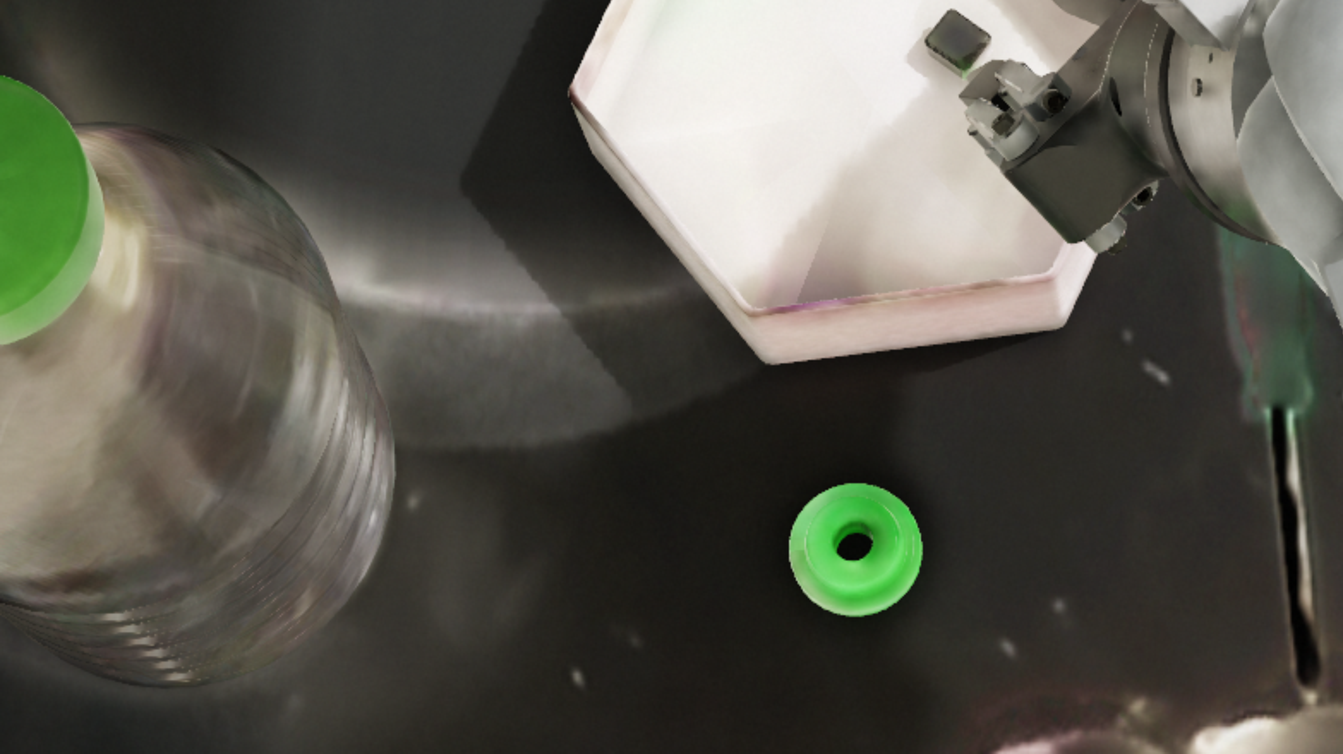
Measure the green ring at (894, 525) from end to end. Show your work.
Real span ~ 3.2 cm
Endpoints: (809, 596), (902, 503)
Span in the image = sqrt((902 - 809)**2 + (596 - 503)**2) = 132 px
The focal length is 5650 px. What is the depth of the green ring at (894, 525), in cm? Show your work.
Distance from the camera = focal length * real span / span in the image = 5650 * 3.2 / 132 = 137.0 cm
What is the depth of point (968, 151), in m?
1.434
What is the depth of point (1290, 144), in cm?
110.0
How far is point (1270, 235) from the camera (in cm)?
117.7
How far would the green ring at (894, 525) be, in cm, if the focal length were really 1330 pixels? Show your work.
Distance from the camera = focal length * real span / span in the image = 1330 * 3.2 / 132 = 32.2 cm
